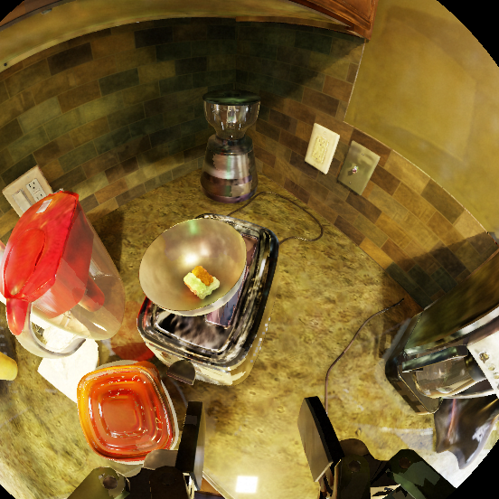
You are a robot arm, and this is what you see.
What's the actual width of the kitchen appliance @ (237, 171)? 15.2 cm
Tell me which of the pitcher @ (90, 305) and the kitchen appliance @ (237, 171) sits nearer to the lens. The pitcher
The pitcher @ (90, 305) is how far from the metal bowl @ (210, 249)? 20.9 cm
